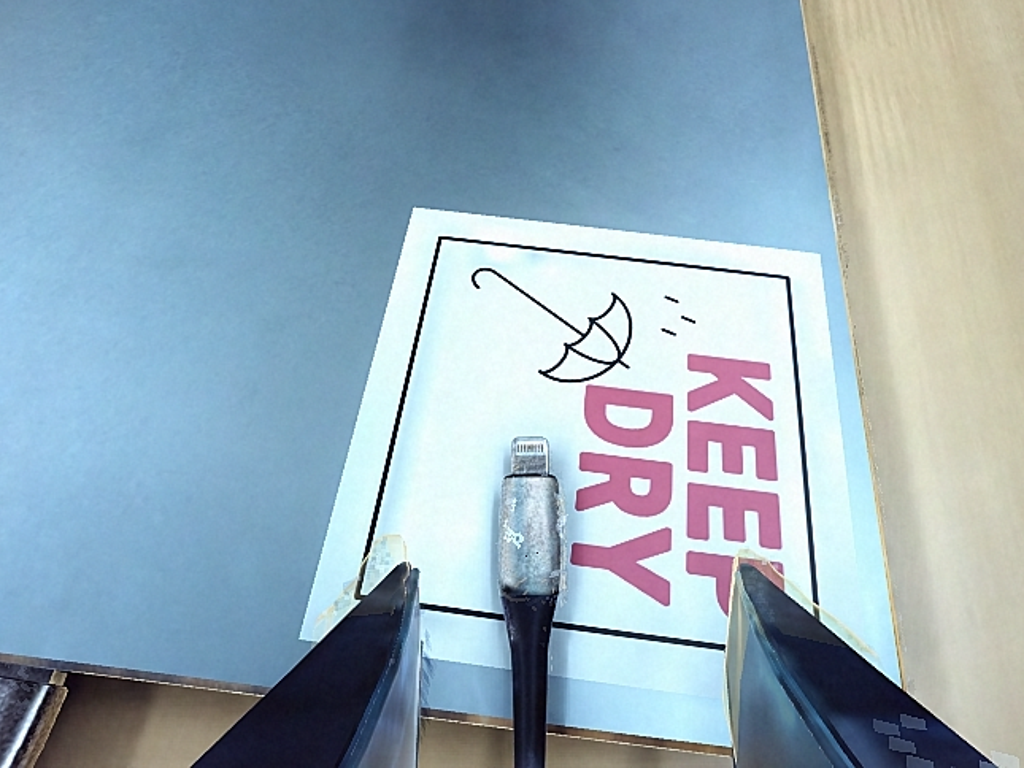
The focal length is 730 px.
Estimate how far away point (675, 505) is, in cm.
12.9
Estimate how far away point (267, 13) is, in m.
0.200
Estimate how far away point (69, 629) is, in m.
0.116
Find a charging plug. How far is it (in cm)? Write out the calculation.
Pixel: (529, 635)
Endpoints: (502, 603), (568, 600)
Size in the image = √((568 - 502)² + (603 - 600)²) = 66 px
Real size ≈ 1.1 cm
Depth = focal length · real size / size in the image = 730 · 1.1 / 66 = 12.2 cm
